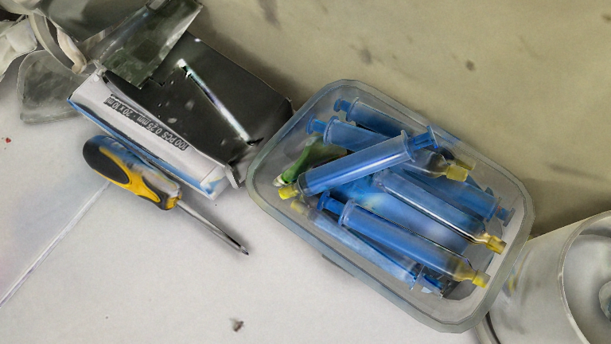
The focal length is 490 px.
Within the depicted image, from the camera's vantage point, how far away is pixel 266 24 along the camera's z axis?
37.5 cm

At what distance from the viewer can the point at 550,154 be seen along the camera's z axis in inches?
10.96

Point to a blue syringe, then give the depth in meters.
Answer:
[375,155], 0.305 meters

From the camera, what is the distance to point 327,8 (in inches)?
12.08

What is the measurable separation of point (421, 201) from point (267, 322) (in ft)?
0.462

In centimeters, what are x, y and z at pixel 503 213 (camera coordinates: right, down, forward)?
(12.4, 2.6, 31.0)

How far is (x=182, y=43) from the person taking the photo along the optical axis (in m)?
0.408

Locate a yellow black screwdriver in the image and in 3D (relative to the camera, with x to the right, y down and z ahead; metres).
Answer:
(130,170), at (-0.137, -0.002, 0.388)

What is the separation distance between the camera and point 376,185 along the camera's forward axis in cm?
32.9

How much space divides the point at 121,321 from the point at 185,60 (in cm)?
20.8

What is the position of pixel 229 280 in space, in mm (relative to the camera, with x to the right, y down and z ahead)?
(-57, 82, 372)

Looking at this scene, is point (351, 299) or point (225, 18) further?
point (225, 18)

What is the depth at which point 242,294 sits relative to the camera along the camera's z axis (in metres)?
0.366

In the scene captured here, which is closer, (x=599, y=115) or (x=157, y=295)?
(x=599, y=115)

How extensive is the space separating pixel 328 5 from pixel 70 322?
29.5 cm

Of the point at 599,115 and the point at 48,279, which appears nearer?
the point at 599,115

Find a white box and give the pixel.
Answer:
(126, 119)

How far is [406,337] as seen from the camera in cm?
34.2

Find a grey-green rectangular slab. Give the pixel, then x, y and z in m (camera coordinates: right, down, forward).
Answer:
(149,53), at (-0.126, -0.096, 0.402)

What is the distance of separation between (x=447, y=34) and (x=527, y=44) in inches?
1.68

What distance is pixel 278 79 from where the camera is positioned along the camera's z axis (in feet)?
1.452
